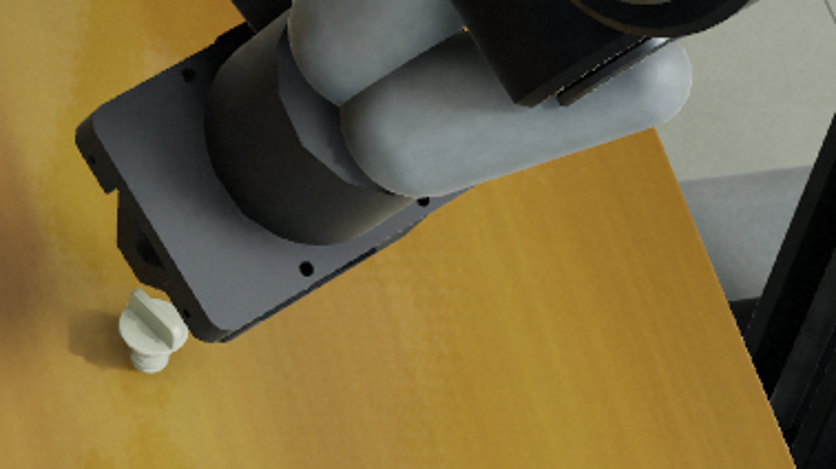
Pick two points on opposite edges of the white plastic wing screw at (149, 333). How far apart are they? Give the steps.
Real size ~ 2.0 cm
Edges: (119, 319), (179, 348)
Apparent size = sqrt((179 - 119)**2 + (348 - 319)**2) = 67 px
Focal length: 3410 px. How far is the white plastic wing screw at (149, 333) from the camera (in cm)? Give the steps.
Depth = focal length * real size / apparent size = 3410 * 2.0 / 67 = 101.8 cm
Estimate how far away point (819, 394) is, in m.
1.563
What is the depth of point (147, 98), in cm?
85.1
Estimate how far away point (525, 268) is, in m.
1.037
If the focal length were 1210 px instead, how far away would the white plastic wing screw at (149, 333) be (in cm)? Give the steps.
Depth = focal length * real size / apparent size = 1210 * 2.0 / 67 = 36.1 cm
